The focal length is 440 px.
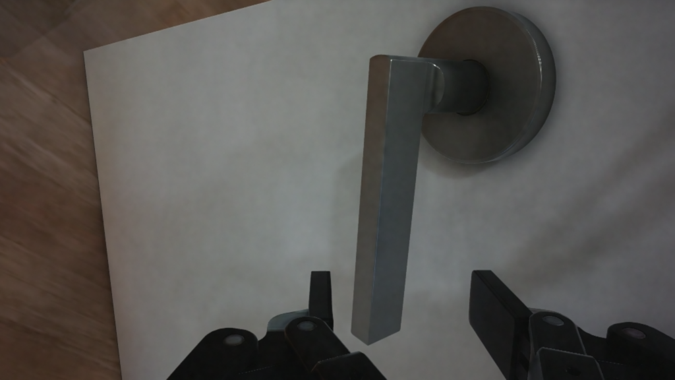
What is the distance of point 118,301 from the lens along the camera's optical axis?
948 mm

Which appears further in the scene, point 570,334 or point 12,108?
point 12,108

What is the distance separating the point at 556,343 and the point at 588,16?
0.12 meters

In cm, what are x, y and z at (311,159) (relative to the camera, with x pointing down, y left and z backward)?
(-2.2, 1.8, -31.1)

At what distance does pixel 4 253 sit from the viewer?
88.0 cm

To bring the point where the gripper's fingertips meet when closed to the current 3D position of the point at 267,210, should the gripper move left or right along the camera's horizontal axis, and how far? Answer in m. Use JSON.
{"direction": "left", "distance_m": 0.082}

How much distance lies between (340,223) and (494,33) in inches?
6.18

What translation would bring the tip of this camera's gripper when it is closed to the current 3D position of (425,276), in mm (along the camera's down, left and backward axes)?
(8, -25, -73)

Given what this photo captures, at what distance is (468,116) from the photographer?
0.19 meters

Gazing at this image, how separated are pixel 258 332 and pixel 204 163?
18.1 cm

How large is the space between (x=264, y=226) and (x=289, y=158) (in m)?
0.08

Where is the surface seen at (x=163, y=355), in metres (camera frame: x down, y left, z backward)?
(0.267, 0.281, -0.712)

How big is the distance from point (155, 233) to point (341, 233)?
0.45 metres

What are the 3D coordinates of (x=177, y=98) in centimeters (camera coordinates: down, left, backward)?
(-10.3, 18.0, -50.0)

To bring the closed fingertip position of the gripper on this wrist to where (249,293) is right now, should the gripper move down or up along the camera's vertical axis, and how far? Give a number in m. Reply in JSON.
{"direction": "down", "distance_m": 0.060}

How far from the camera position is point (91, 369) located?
3.365 ft

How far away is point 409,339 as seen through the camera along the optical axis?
25.9cm

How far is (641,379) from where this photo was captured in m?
0.11

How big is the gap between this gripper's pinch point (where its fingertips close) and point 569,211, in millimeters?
76

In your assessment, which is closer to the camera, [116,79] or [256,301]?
[256,301]

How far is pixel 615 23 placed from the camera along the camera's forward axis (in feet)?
0.51

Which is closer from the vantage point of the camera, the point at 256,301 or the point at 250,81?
the point at 250,81

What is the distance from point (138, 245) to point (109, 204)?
0.659 feet

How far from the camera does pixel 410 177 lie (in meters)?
0.17

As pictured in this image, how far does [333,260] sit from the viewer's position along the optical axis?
1.007ft

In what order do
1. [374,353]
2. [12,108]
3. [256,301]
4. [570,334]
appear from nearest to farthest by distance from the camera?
[570,334] → [374,353] → [256,301] → [12,108]

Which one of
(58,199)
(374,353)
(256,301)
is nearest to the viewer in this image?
(374,353)
